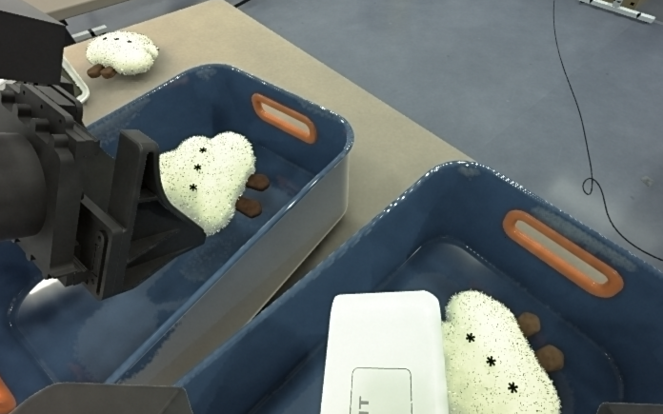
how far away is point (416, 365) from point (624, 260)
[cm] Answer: Close to 16.5 cm.
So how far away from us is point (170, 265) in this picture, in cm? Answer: It's roughly 33.1 cm from the lens.
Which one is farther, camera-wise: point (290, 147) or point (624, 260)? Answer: That's point (290, 147).
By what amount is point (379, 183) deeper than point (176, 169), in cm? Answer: 7.5 cm, approximately.
